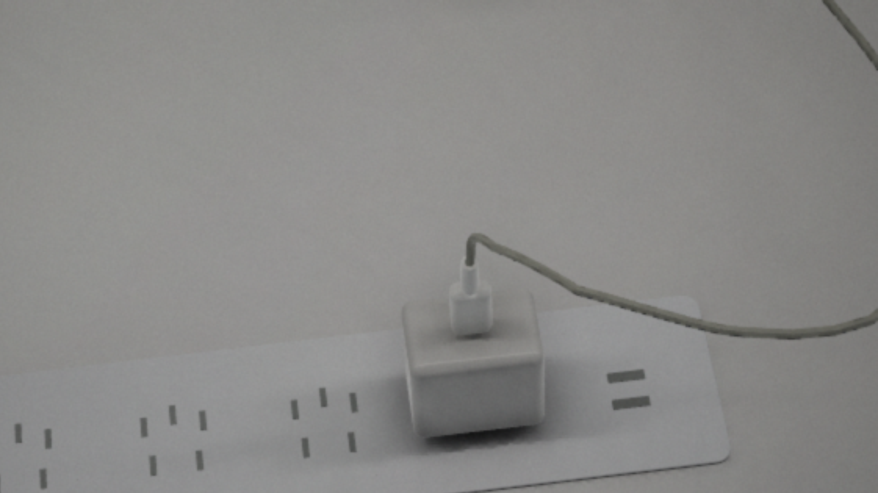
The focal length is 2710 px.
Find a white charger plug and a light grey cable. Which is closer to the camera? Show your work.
White charger plug: pixel (487, 376), depth ≈ 71.8 cm
Light grey cable: pixel (860, 321), depth ≈ 62.6 cm
Compare the depths: 62.6 < 71.8
Closer to the camera: light grey cable
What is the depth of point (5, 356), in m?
0.767
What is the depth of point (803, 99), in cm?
80.8
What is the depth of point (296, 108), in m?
0.816
